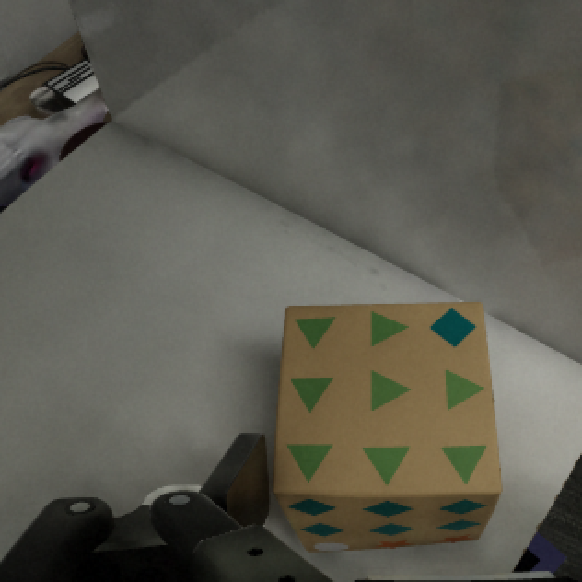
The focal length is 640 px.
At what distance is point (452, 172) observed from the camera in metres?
0.199

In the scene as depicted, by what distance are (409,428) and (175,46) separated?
0.185 metres

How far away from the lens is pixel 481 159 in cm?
18.6

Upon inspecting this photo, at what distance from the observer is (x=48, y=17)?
3.690 feet

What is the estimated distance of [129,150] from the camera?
1.089ft

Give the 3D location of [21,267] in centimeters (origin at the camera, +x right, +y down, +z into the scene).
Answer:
(-13.1, -1.1, 29.4)

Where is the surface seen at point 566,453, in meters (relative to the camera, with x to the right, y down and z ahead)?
(0.094, 0.057, 0.203)

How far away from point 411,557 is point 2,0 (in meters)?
1.179

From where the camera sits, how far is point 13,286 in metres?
0.288

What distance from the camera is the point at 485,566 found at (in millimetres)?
186

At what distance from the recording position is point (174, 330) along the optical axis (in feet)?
0.850

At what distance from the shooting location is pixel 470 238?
0.711 feet
